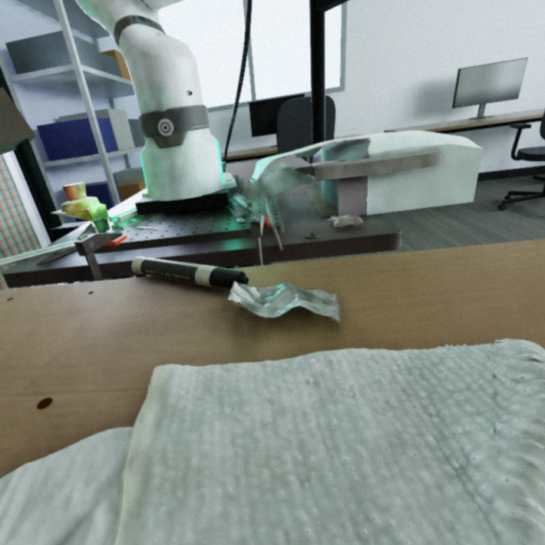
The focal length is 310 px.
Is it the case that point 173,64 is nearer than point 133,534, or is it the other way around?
point 133,534

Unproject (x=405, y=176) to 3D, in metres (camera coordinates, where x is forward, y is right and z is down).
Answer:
(0.487, 0.188, -0.140)

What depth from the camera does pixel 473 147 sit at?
0.483m

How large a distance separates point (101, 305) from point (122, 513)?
17.5 cm

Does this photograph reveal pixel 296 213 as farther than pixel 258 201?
No

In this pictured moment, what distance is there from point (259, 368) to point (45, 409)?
11.1cm

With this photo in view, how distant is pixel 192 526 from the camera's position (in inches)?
3.48

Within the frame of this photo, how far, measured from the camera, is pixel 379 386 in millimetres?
131

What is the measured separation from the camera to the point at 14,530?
8.5 cm

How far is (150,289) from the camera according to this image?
0.824 feet

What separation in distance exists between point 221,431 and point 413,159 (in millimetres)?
453

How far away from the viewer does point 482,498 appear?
0.302 ft

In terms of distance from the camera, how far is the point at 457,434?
0.363 feet

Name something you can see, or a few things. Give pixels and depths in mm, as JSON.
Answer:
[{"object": "white bracket", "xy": [28, 255], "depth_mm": 468}, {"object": "marker", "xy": [170, 266], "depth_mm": 255}, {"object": "crumpled wrapper", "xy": [245, 297], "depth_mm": 208}]

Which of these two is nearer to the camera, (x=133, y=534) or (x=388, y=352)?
(x=133, y=534)

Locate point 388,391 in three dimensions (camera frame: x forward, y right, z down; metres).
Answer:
(0.128, 0.044, 0.047)

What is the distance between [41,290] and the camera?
10.43 inches

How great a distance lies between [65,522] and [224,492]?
2.09 inches
